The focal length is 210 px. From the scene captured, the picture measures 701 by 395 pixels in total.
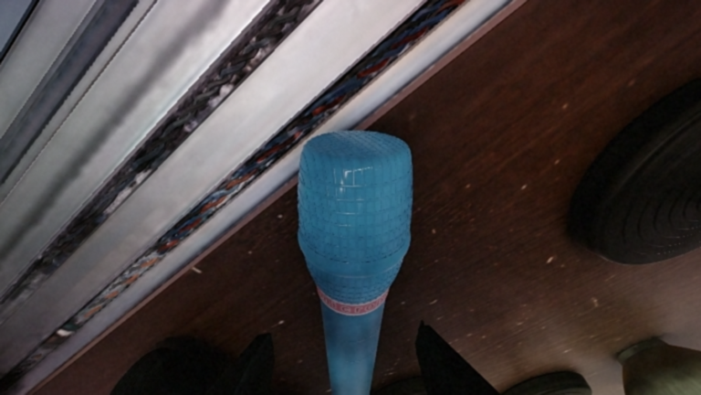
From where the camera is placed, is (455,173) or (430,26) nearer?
(430,26)

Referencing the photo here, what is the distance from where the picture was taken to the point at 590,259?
15.4cm

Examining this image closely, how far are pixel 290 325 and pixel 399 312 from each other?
0.08 m

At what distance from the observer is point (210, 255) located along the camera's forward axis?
0.12 meters

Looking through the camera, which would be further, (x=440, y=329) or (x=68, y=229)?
(x=440, y=329)

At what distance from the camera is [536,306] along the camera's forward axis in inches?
6.97

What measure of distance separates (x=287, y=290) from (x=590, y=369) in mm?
377

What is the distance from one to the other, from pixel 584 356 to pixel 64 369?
0.47 meters

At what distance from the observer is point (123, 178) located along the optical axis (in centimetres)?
9.2

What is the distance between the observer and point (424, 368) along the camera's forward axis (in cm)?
8.1

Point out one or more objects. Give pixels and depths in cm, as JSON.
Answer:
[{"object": "blue microphone", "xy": [360, 266], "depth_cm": 6.9}]

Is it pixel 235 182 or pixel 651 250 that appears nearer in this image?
pixel 235 182

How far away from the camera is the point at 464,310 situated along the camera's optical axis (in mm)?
169

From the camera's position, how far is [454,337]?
187 mm

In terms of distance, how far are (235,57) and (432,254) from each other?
14.1 cm

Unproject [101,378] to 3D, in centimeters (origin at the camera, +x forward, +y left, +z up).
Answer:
(16.2, 18.9, -13.8)

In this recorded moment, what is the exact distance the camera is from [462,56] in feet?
0.28

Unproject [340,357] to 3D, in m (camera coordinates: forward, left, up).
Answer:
(0.116, 0.005, -0.087)
